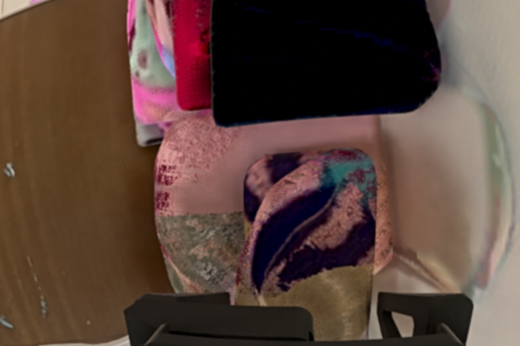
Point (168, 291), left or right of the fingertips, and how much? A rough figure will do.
0.14 m to the left

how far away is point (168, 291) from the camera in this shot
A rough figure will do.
Approx. 0.31 m

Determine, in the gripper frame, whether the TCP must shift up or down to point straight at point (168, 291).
Down

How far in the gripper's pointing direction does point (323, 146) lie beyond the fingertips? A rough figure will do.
Approx. 0.07 m

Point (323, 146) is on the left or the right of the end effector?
Right

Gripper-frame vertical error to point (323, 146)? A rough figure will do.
0.10 m up

